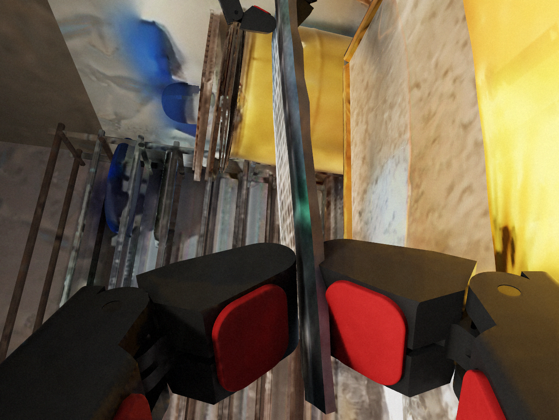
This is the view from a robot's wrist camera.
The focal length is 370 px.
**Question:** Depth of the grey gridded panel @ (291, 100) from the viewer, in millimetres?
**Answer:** about 149 mm

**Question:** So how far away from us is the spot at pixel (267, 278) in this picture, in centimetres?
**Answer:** about 12.5 cm

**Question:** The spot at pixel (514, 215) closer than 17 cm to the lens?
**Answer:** no

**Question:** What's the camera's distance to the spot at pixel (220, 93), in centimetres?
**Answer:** about 135.4 cm

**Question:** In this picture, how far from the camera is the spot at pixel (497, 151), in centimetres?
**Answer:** about 32.3 cm

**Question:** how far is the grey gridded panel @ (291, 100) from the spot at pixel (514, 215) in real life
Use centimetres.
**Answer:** about 23.9 cm

